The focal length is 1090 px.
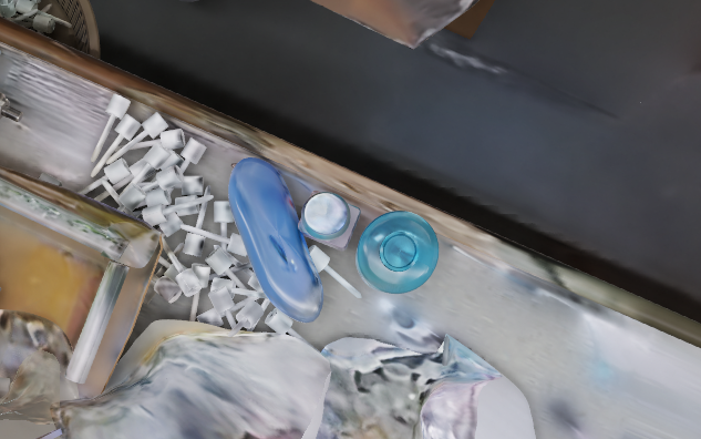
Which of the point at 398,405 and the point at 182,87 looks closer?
the point at 398,405

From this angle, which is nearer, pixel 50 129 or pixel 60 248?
pixel 60 248

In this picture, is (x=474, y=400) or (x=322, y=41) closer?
(x=474, y=400)

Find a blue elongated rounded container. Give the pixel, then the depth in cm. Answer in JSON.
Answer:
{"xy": [298, 291], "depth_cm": 107.6}

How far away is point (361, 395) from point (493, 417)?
0.443 ft

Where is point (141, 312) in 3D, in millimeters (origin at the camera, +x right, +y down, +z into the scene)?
(-215, 95, 1127)

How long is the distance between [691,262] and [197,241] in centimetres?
104.5

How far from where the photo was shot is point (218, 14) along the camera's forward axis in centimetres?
185.5

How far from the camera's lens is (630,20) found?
1.887 meters

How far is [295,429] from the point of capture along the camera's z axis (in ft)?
3.455

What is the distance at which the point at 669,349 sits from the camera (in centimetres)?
114.9

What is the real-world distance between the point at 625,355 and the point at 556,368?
0.074 m

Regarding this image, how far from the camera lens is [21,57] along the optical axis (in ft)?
3.749

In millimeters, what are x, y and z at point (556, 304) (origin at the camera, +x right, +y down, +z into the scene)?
(216, 89, 1148)

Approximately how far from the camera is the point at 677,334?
114.2cm

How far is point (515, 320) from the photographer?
114.4cm

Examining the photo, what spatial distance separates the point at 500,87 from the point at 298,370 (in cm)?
92.1

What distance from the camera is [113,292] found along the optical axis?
3.319 feet
